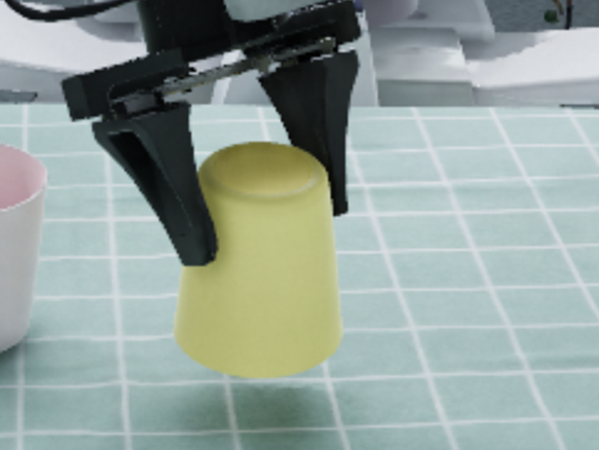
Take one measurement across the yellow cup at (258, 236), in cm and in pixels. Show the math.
True size ≈ 10.2 cm
Edges: (258, 142), (258, 377)
Size in pixels = 377 − 142 = 235 px
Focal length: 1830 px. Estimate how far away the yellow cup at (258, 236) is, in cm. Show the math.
Distance from the camera = focal length × true size / size in pixels = 1830 × 10.2 / 235 = 79.4 cm
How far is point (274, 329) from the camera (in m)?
0.780
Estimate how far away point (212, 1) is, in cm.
76.1
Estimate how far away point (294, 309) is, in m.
0.779
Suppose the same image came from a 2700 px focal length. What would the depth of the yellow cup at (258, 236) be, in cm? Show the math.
Distance from the camera = focal length × true size / size in pixels = 2700 × 10.2 / 235 = 117.2 cm
